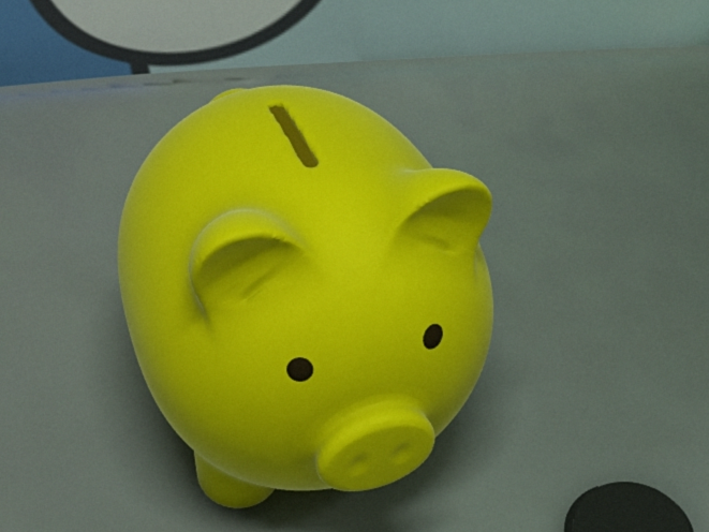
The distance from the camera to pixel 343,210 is 53 cm.
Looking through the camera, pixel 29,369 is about 61 cm away.
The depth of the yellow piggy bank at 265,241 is 52 cm.
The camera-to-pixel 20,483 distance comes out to 59 cm.
